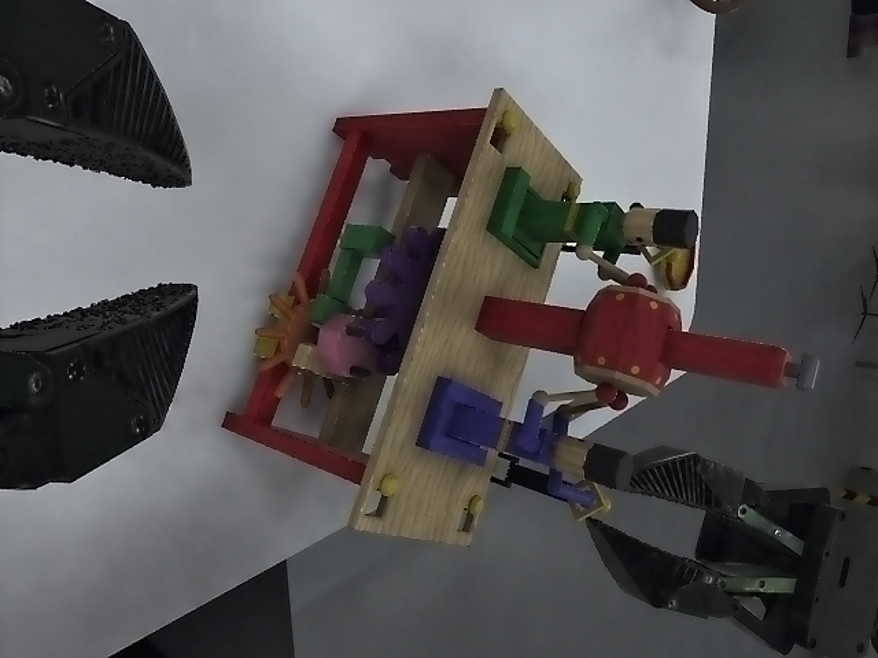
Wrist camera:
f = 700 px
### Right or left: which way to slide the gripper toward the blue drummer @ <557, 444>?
Right

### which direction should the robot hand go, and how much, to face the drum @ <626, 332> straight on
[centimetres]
Right 13.7 cm, down 3.5 cm

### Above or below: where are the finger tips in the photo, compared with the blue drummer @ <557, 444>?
Above

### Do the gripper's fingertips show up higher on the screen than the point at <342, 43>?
No

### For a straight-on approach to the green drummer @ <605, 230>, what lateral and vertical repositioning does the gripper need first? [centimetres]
Right 13.3 cm, up 0.1 cm

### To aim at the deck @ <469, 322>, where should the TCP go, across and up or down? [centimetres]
Right 7.9 cm, down 3.9 cm

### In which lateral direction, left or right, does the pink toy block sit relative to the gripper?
Right

